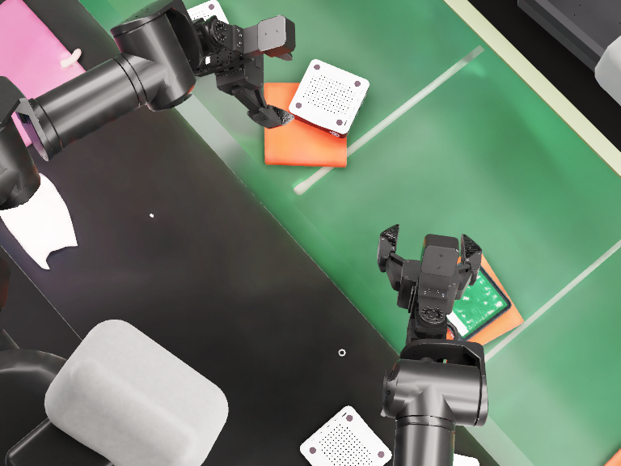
measured depth of point (x=567, y=324) ... 1.85m.
the white perforated square near (x=354, y=424) camera distance ... 1.79m.
distance from camera to point (x=85, y=354) ... 1.08m.
estimated depth of point (x=280, y=264) ... 1.87m.
real distance point (x=439, y=107) to the white perforated square near (x=354, y=424) ... 0.54m.
Euclidean distance point (x=85, y=354) to point (x=530, y=167) ... 1.03m.
point (x=567, y=324) → point (x=499, y=296) length ... 0.12m.
point (x=439, y=107) z-depth ... 1.95m.
